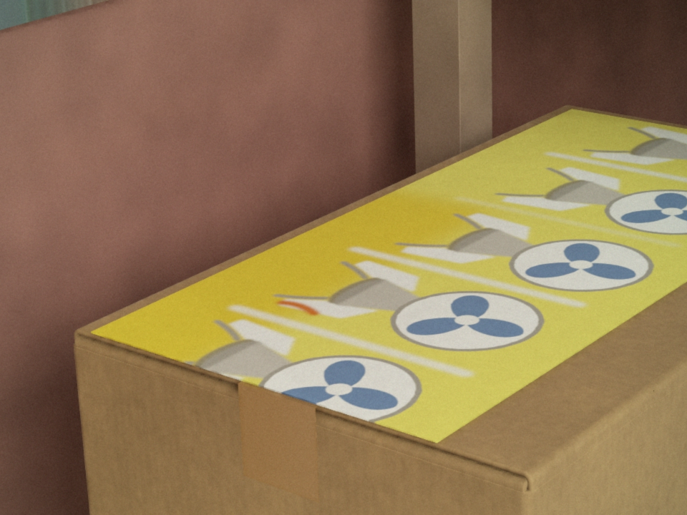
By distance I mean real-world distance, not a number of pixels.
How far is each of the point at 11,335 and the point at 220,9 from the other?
258 mm

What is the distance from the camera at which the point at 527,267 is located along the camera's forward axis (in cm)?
100.8

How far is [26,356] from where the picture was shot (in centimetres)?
111.8

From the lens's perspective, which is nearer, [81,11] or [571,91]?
[81,11]

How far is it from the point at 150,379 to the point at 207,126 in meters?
0.320

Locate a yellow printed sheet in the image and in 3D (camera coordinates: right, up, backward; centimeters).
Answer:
[614, 206], at (16.2, 3.1, -109.5)

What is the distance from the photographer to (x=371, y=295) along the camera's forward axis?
979 millimetres

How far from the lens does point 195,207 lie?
1214 millimetres

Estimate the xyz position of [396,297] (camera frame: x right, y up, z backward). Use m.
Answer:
(0.028, -0.021, -0.975)

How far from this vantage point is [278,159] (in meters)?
1.273

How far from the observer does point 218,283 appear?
1.002 meters

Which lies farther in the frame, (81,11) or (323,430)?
(81,11)

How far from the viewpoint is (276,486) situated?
88.9 cm

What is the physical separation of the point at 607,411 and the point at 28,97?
1.381 ft

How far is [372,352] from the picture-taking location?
90.9 cm

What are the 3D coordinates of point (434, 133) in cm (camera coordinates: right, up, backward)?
(6.4, 8.7, -128.5)

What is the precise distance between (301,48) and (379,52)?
0.091 meters

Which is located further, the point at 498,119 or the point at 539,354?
the point at 498,119
